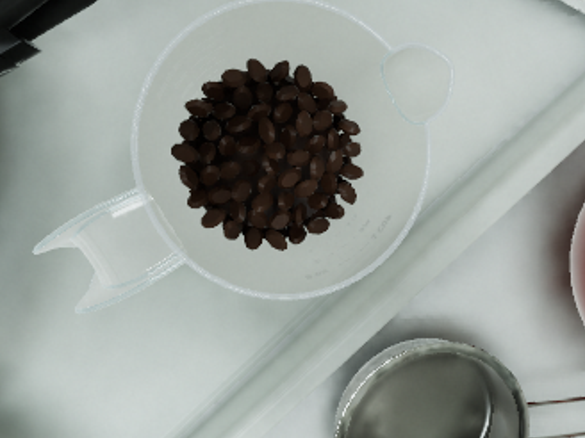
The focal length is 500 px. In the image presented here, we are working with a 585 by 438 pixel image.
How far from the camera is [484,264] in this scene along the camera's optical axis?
0.800 ft

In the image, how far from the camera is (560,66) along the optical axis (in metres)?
0.236

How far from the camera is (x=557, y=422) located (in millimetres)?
259

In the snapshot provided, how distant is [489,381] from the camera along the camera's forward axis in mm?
247

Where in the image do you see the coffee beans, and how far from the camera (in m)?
[239, 170], 0.193 m

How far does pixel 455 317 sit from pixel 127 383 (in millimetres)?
158

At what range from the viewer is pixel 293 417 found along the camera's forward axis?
238 millimetres

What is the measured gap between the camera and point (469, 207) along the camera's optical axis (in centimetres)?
20.9

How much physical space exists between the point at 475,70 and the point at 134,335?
0.196 metres

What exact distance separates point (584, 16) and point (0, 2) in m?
0.246

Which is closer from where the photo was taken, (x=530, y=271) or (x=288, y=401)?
(x=288, y=401)

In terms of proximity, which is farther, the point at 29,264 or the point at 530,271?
the point at 530,271

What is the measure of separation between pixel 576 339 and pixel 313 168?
0.599ft

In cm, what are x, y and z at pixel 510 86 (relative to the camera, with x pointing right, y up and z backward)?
(10.6, 6.3, -23.3)

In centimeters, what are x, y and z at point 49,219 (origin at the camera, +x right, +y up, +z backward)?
(-9.8, -0.1, -21.2)

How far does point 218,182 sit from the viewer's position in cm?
19.2

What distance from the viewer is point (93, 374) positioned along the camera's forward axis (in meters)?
0.221
